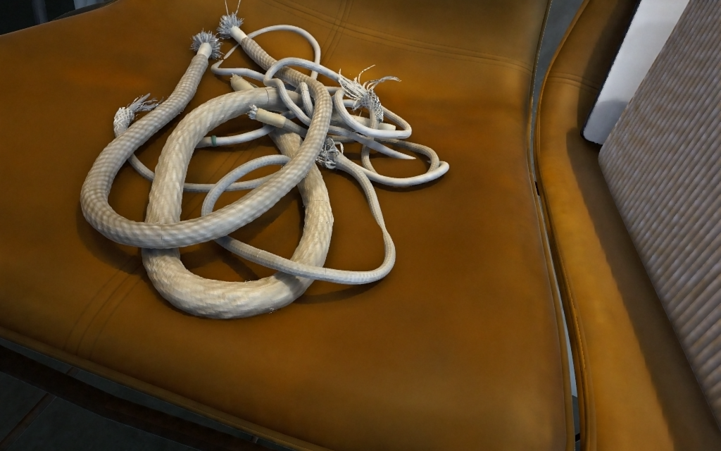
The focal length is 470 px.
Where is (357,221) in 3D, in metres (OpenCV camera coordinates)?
(-0.002, -0.003, 0.308)

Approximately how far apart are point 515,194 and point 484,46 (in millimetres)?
206

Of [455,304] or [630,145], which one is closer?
[455,304]

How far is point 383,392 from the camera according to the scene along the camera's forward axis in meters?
0.210

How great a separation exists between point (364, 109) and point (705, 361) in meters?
0.325

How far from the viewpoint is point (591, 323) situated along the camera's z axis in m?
0.238

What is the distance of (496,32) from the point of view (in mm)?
464

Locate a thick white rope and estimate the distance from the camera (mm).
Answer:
(193,299), 230 mm

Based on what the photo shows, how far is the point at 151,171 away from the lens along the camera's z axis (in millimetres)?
312

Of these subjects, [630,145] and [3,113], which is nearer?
[3,113]

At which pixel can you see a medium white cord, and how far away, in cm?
(252, 253), 25.2 cm

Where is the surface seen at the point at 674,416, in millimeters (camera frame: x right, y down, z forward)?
(138, 84, 205)

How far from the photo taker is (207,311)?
0.231 m

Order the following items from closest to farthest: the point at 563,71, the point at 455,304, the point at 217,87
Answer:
the point at 455,304
the point at 217,87
the point at 563,71

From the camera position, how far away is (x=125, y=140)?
1.002 feet

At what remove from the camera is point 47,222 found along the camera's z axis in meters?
0.262

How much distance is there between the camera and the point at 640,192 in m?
0.325

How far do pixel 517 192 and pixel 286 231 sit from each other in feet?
0.554

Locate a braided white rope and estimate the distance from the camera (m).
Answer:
(127, 232), 0.237 m

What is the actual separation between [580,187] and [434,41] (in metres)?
0.227
